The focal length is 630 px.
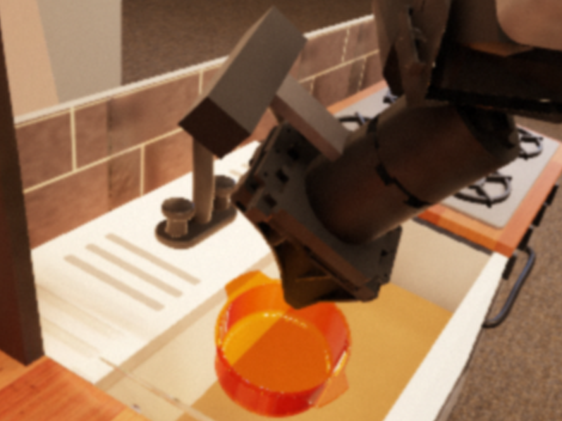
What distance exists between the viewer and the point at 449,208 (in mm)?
603

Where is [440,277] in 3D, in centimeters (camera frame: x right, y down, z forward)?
(16.0, 6.7, 60.3)

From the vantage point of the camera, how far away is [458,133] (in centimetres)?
27.5

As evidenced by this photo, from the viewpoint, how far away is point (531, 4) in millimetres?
184

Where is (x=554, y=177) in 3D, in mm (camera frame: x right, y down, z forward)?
(326, -39, 701)

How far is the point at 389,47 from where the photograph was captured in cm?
32.1

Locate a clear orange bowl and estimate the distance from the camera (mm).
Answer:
(286, 366), 428 mm

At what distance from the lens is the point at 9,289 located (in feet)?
1.20

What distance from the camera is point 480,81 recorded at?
24.3cm

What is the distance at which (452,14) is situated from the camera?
0.767 feet

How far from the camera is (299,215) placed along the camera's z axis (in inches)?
13.18
